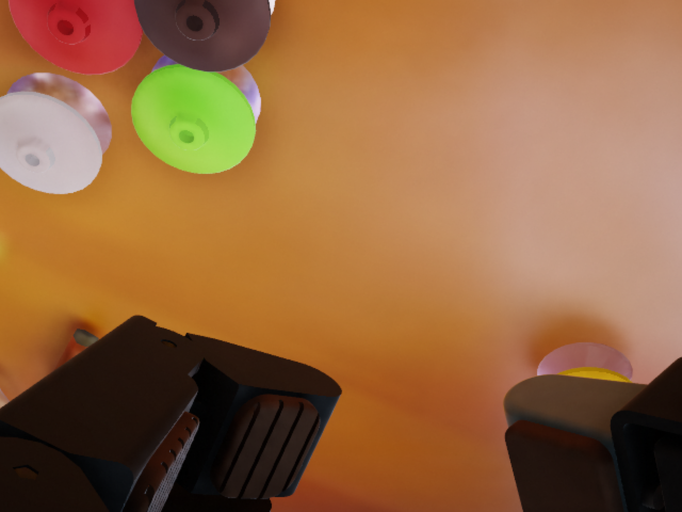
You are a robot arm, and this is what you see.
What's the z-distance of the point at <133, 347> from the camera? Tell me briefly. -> I'd estimate 12.5 cm.
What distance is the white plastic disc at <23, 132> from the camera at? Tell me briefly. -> About 17.7 cm.
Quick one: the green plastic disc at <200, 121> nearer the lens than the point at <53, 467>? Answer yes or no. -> No.
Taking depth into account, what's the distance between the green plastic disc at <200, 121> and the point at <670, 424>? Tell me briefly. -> My estimate is 10.0 cm.
